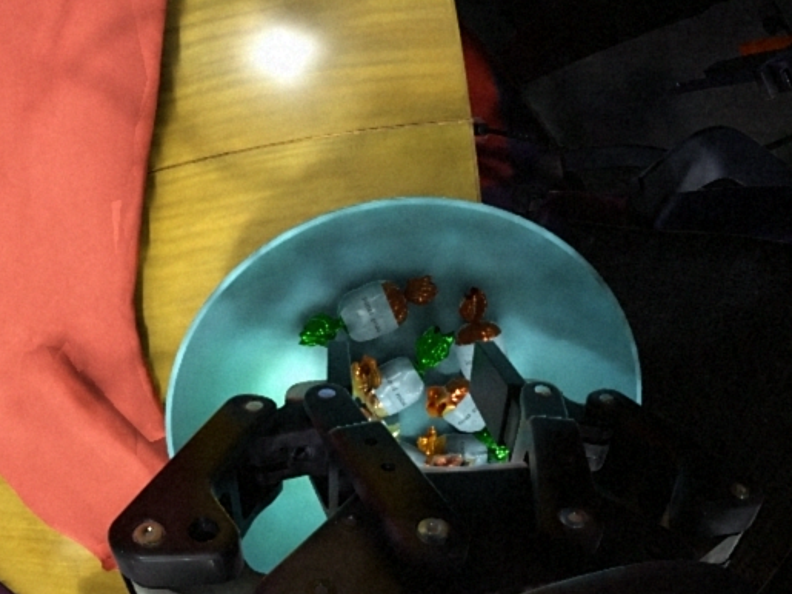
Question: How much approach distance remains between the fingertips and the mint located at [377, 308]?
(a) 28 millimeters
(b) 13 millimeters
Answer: a

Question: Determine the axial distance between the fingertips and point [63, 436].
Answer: 18 millimeters.

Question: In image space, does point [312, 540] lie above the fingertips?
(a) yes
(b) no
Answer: b

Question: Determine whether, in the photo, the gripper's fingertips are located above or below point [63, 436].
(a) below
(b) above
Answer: b

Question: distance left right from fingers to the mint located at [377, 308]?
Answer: Left: 9 millimeters.

